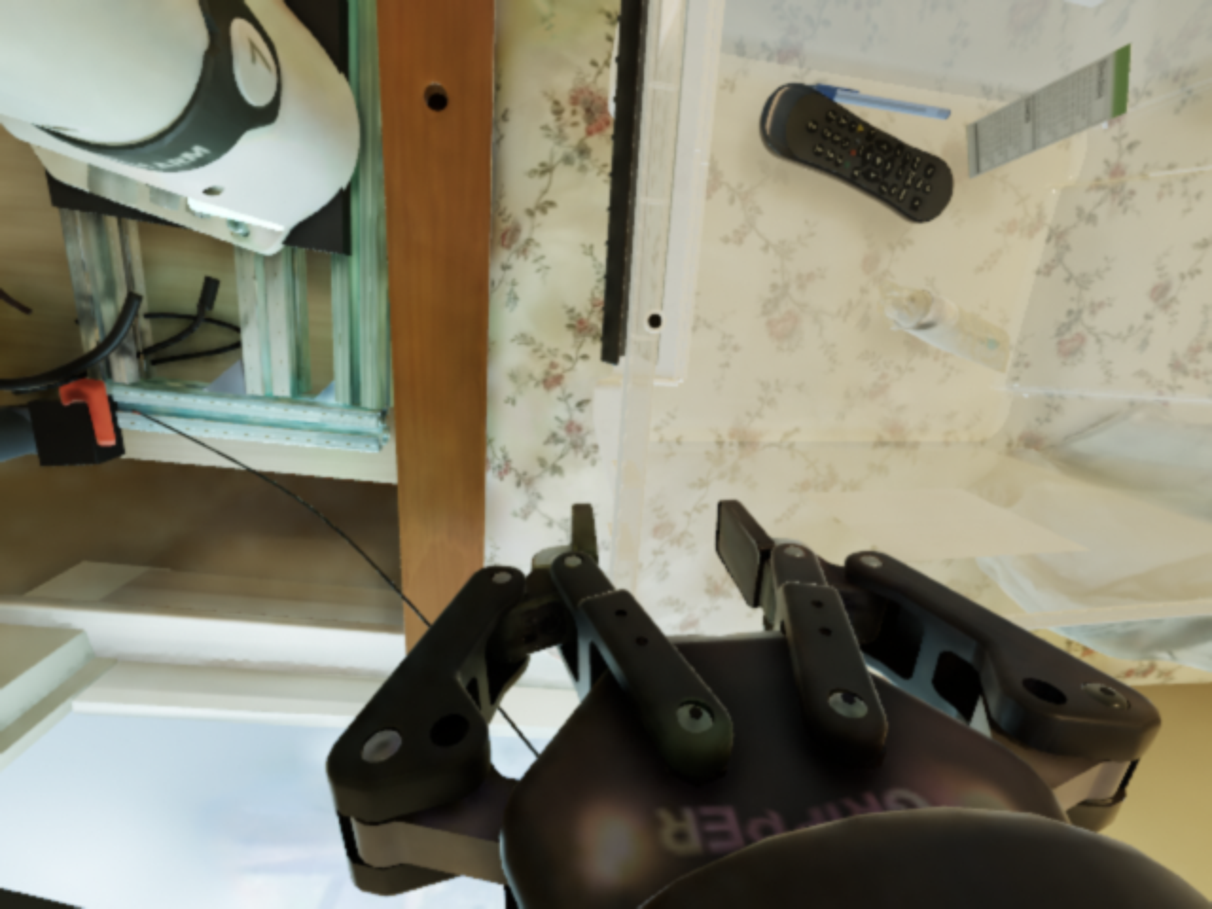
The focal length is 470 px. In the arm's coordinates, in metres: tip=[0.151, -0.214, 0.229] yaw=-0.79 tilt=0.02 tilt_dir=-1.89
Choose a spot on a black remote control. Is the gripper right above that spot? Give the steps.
Black remote control: pixel (851, 146)
Spot straight below the gripper: (597, 386)
Offset right in the picture ≈ 0.213 m
Offset up in the picture ≈ 0.197 m
Picture right, in the arm's axes = (cos(yaw), sin(yaw)) = (cos(-0.79), sin(-0.79)) = (0.704, -0.710)
Picture up, in the arm's axes = (-sin(yaw), cos(yaw)) = (0.710, 0.704)
Move = offset right × picture right + offset up × picture up = 0.213 × (0.704, -0.710) + 0.197 × (0.710, 0.704) = (0.290, -0.013) m
New position = tip + move = (0.151, -0.214) + (0.290, -0.013) = (0.441, -0.227) m
Distance to move = √(0.290² + (-0.013)²) = 0.290 m
Lined up (within 0.02 m)? 0.290 ≥ 0.02, so no
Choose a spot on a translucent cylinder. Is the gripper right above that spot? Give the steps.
Translucent cylinder: pixel (896, 309)
Spot straight below the gripper: (597, 386)
Offset right in the picture ≈ 0.278 m
Offset up in the picture ≈ 0.068 m
Picture right, in the arm's axes = (cos(yaw), sin(yaw)) = (cos(-0.79), sin(-0.79)) = (0.704, -0.710)
Picture up, in the arm's axes = (-sin(yaw), cos(yaw)) = (0.710, 0.704)
Move = offset right × picture right + offset up × picture up = 0.278 × (0.704, -0.710) + 0.068 × (0.710, 0.704) = (0.244, -0.150) m
New position = tip + move = (0.151, -0.214) + (0.244, -0.150) = (0.395, -0.364) m
Distance to move = √(0.244² + (-0.150)²) = 0.286 m
Lined up (within 0.02 m)? 0.286 ≥ 0.02, so no
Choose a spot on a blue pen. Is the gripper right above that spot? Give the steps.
Blue pen: pixel (860, 99)
Spot straight below the gripper: (597, 386)
Offset right in the picture ≈ 0.228 m
Offset up in the picture ≈ 0.237 m
Picture right, in the arm's axes = (cos(yaw), sin(yaw)) = (cos(-0.79), sin(-0.79)) = (0.704, -0.710)
Picture up, in the arm's axes = (-sin(yaw), cos(yaw)) = (0.710, 0.704)
Move = offset right × picture right + offset up × picture up = 0.228 × (0.704, -0.710) + 0.237 × (0.710, 0.704) = (0.329, 0.005) m
New position = tip + move = (0.151, -0.214) + (0.329, 0.005) = (0.480, -0.209) m
Distance to move = √(0.329² + 0.005²) = 0.329 m
Lined up (within 0.02 m)? 0.329 ≥ 0.02, so no
